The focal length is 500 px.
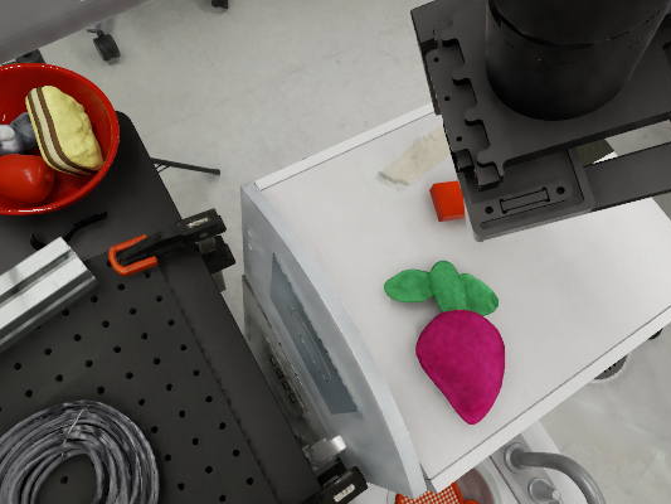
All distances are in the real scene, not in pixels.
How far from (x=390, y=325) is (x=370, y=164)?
0.133 meters

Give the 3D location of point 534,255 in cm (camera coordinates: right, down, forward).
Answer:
(15.8, 0.2, 39.8)

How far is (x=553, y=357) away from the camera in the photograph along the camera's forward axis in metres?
0.371

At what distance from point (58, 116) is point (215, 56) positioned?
106.6 centimetres

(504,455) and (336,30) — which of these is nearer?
(504,455)

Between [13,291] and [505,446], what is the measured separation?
2.090 feet

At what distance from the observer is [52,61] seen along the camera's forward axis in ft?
4.348

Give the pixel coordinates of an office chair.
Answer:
[103,43]

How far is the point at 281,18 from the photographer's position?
150.1cm

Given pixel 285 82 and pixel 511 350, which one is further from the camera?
pixel 285 82

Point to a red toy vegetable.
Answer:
[28, 184]

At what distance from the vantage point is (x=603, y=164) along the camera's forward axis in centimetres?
21.8

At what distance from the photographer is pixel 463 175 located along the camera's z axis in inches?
8.95

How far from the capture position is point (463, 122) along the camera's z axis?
0.720 feet

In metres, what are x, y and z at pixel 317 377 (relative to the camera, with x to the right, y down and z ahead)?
(-0.015, 0.109, 0.430)

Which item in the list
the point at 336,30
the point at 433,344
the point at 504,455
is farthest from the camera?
the point at 336,30

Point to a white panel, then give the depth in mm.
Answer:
(301, 300), 359 mm

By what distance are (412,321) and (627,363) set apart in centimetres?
116.9

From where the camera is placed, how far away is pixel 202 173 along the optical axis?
50.35 inches

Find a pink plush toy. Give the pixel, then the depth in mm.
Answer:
[455, 347], 324 mm

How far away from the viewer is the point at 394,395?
0.342 meters
